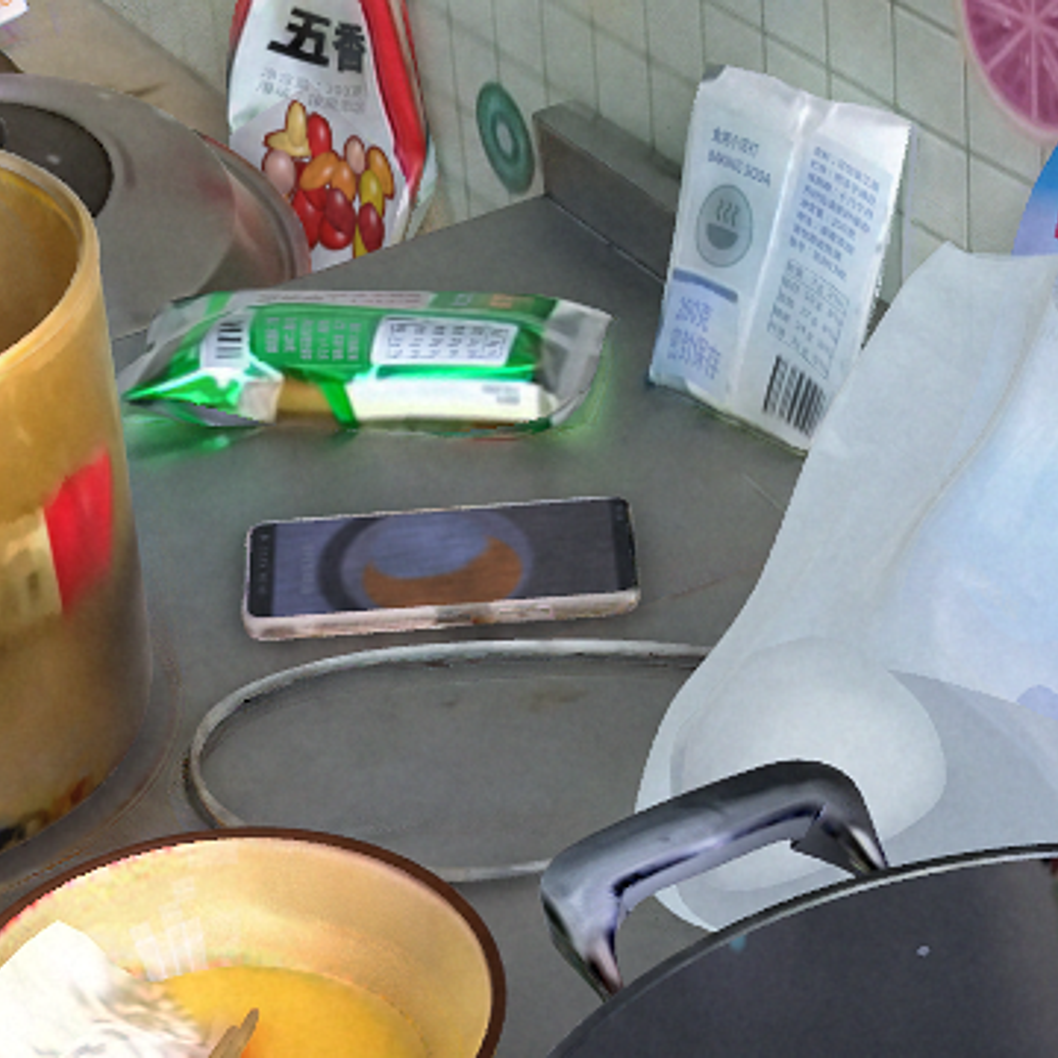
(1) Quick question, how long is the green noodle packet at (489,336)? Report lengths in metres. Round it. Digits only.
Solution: 0.2
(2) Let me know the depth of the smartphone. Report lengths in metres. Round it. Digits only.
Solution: 1.5
